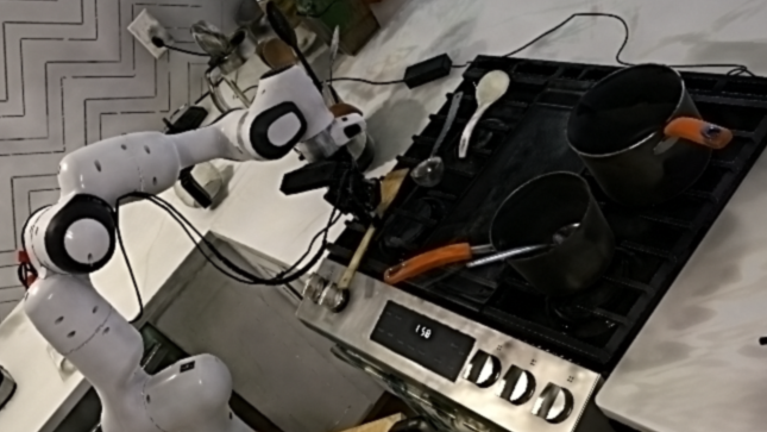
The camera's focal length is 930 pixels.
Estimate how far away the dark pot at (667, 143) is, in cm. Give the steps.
Physical size ≈ 18.0 cm
Edges: (594, 177), (688, 94)
Size in the image = √((688 - 594)² + (177 - 94)²) = 125 px
Distance = focal length × physical size / size in the image = 930 × 18.0 / 125 = 133.9 cm
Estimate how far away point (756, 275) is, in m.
1.277
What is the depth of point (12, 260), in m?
2.669
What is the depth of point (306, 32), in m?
2.550
